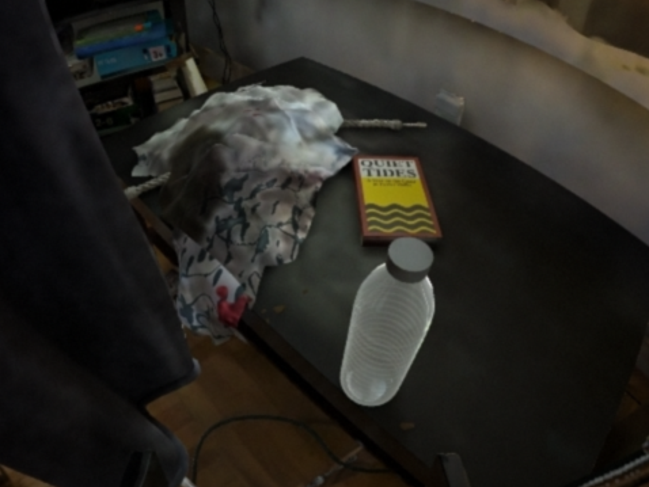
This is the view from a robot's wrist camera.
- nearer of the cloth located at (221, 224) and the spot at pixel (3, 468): The cloth located at (221, 224)
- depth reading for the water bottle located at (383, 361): 0.312 metres
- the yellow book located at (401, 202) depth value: 0.573 metres
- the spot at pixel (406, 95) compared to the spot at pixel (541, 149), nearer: The spot at pixel (541, 149)
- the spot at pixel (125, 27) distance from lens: 1.180 metres
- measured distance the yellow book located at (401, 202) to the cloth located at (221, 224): 0.244 metres
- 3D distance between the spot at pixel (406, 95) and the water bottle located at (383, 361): 0.953 metres
